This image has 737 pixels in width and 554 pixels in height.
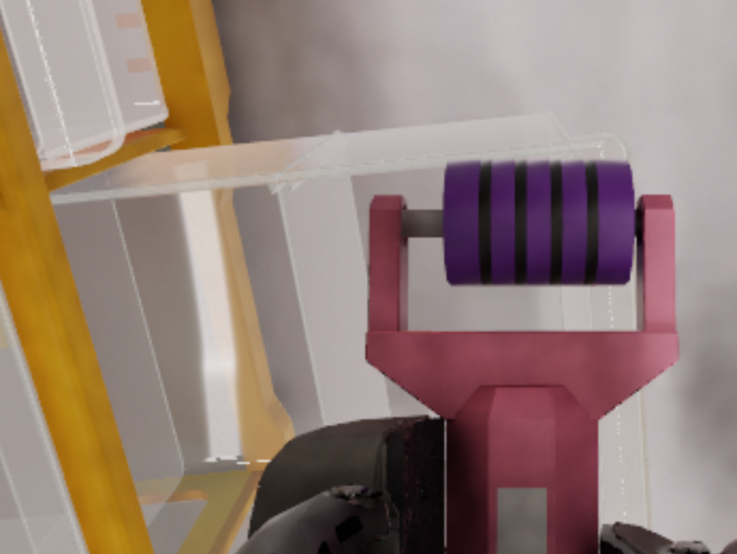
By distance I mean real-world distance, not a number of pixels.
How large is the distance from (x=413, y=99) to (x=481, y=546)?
17.6 cm

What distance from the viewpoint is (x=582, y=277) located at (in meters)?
0.134

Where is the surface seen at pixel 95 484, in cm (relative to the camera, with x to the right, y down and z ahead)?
(-5.8, 4.5, 19.0)

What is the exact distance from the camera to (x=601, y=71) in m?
0.257

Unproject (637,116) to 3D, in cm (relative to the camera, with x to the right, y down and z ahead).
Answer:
(9.1, -5.5, 26.0)

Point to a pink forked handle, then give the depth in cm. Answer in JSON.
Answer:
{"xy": [535, 413], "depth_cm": 12.6}

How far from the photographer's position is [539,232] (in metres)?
0.130

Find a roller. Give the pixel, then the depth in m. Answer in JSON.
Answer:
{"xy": [569, 240], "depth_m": 0.129}

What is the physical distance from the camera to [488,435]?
0.127m

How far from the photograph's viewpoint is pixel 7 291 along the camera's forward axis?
7.03 inches

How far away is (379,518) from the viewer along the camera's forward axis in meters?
0.099

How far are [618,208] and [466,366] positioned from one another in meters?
0.037

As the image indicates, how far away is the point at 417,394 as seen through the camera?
0.136 m

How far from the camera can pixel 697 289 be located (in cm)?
27.4

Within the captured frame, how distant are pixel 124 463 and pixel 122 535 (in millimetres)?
16
